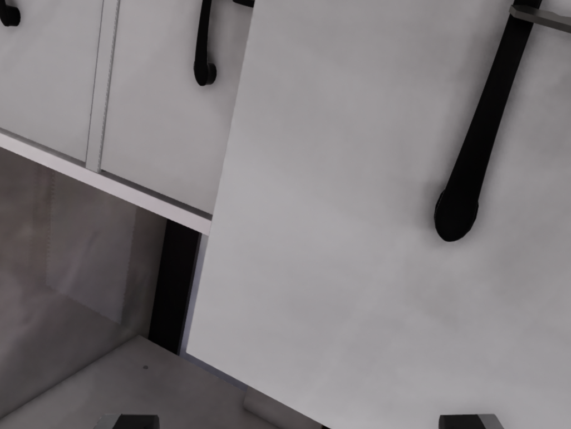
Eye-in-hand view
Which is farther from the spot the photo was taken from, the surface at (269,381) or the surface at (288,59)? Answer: the surface at (269,381)
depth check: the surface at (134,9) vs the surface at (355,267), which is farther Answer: the surface at (134,9)
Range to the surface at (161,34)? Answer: 36.0 cm
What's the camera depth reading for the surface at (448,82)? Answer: 15.0 cm
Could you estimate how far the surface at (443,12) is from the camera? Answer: 14.6 cm
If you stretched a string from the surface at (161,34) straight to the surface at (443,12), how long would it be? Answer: 26.1 cm
